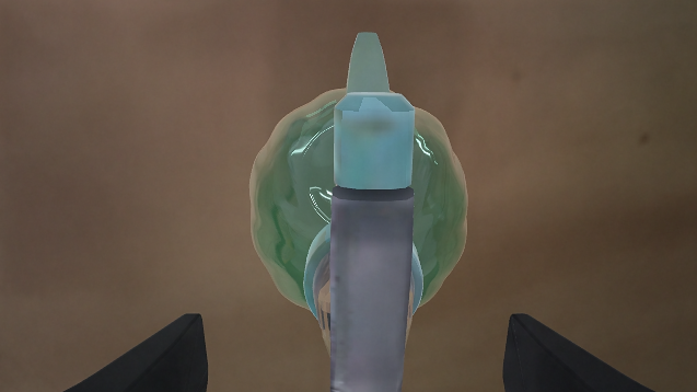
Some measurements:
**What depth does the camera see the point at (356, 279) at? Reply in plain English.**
Judging by eye, the point at (356, 279) is 0.110 m from the camera.

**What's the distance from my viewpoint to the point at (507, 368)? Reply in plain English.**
Seen from the camera, the point at (507, 368) lies at a depth of 0.115 m.

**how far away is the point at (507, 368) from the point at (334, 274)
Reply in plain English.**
From the point at (334, 274) to the point at (507, 368) it is 0.035 m.

